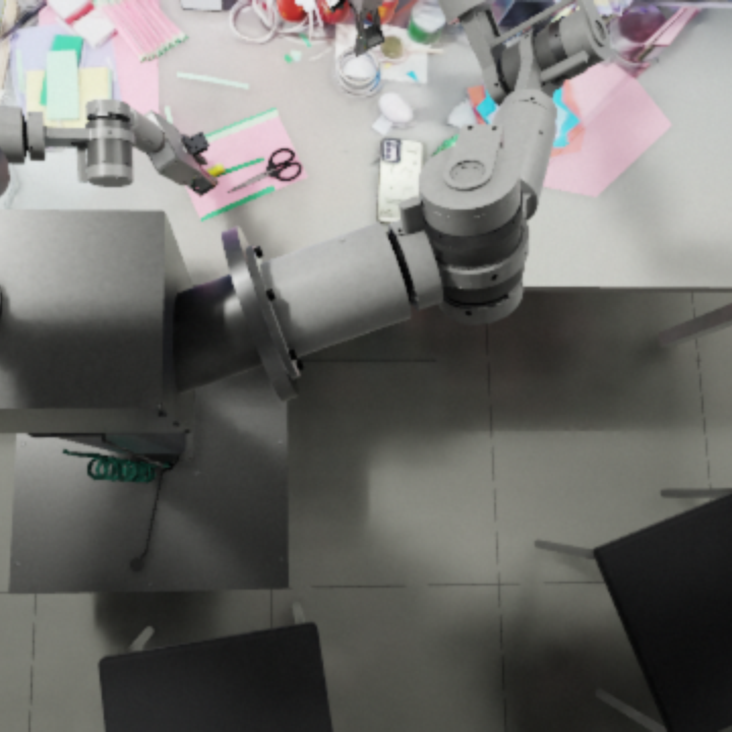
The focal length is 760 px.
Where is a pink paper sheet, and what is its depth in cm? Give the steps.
Pixel: (261, 129)
Opposite edges: (223, 127), (253, 198)
Size in pixels = sqrt((253 - 223)**2 + (198 - 127)**2) = 77 px
Real size ~ 14.5 cm
Distance from the camera = focal length * real size / size in pixels = 760 * 14.5 / 77 = 143.1 cm
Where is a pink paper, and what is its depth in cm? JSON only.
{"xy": [633, 120], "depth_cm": 144.0}
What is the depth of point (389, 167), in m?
1.390
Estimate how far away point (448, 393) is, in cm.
209.3
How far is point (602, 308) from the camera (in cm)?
215.8
